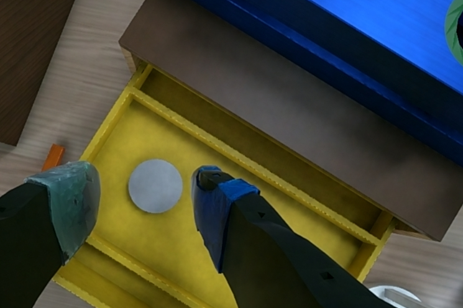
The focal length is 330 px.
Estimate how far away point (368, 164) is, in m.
0.122
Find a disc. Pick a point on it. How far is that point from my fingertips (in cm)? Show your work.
Where the fingertips would meet: pixel (148, 165), depth ≈ 12.2 cm
Disc: pixel (151, 182), depth ≈ 14.6 cm
Ahead = object depth − fingertip depth = 14.6 − 12.2 = 2.4 cm
Right of the fingertips ≈ -0.1 cm
Down from the fingertips ≈ 0.6 cm
Straight-line distance = √(ahead² + right² + down²) = √(2.4² + (-0.1)² + 0.6²) = 2.5 cm
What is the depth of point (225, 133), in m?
0.151
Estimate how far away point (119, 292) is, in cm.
14.2
